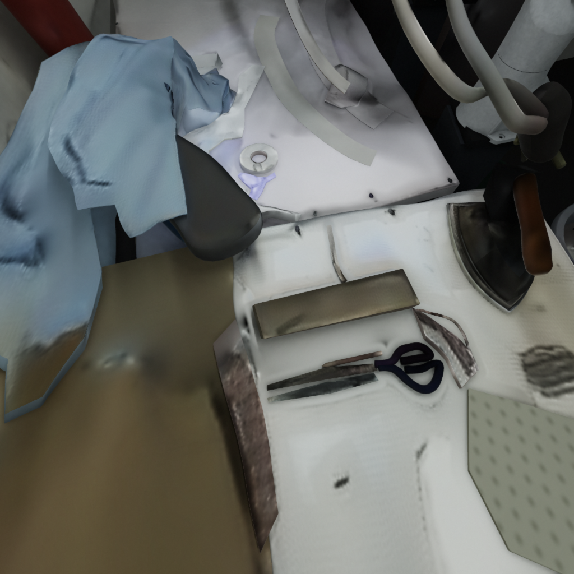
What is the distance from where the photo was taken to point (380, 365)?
0.478 meters

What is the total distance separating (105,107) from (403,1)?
491mm

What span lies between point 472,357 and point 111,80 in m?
0.795

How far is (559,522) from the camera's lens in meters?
0.403

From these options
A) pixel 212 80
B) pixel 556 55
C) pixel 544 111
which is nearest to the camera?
pixel 544 111

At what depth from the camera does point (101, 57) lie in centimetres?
53.7

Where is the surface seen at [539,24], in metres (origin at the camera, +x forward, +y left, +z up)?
(0.535, -0.458, 0.476)

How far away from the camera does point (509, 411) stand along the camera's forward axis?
0.456m

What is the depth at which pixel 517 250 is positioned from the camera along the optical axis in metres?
0.511

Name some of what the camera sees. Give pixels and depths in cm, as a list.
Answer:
- long curved strip (305,40): 64.4 cm
- white tape roll (272,154): 71.1 cm
- light blue cloth (111,117): 51.7 cm
- rectangular block (391,288): 50.2 cm
- steam iron (495,250): 51.1 cm
- dark grey pressing board (217,222): 45.5 cm

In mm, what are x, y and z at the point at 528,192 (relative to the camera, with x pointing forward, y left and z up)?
(472, -386, 151)

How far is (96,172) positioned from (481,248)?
671 mm

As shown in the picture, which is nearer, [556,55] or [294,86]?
[556,55]

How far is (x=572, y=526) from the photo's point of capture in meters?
0.401

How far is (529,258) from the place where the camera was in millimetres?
440

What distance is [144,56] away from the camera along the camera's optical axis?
0.570 metres

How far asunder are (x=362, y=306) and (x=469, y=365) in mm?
196

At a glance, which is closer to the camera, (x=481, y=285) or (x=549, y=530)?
(x=549, y=530)
